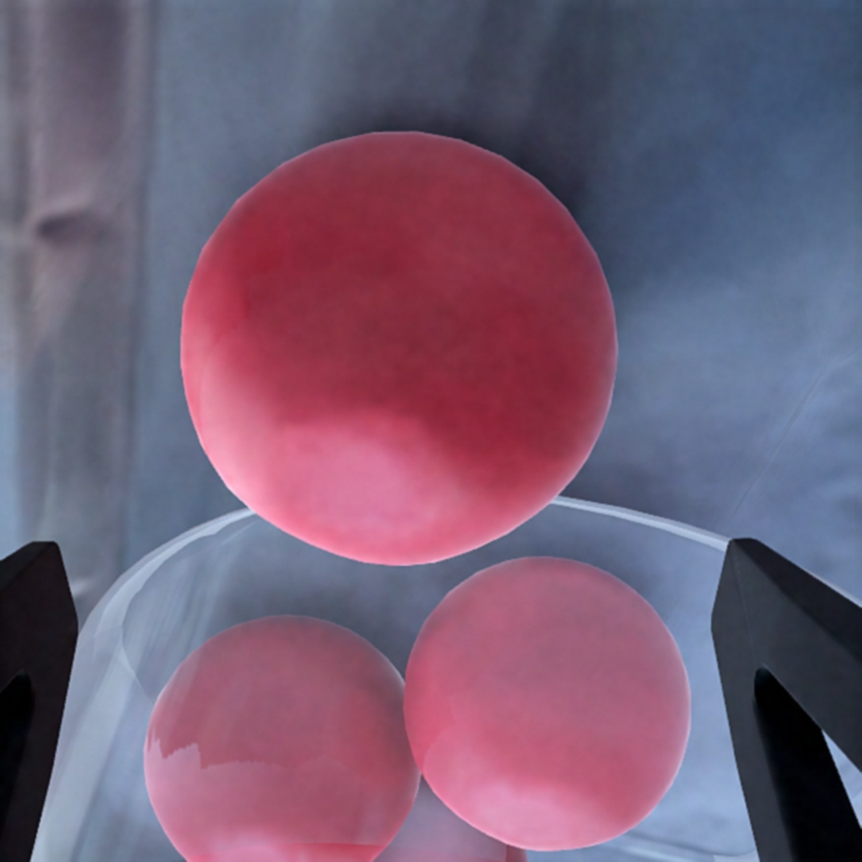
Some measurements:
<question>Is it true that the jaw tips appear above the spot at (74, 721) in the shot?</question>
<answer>Yes.</answer>
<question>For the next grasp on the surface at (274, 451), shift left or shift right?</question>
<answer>Left.</answer>
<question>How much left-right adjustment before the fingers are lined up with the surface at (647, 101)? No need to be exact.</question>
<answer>0.04 metres right.</answer>
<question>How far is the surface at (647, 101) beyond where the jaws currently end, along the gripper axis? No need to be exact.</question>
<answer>0.06 metres.</answer>
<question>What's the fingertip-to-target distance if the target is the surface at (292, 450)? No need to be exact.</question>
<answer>0.02 metres.</answer>
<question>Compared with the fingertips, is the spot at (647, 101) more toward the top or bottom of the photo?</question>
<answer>Top.</answer>
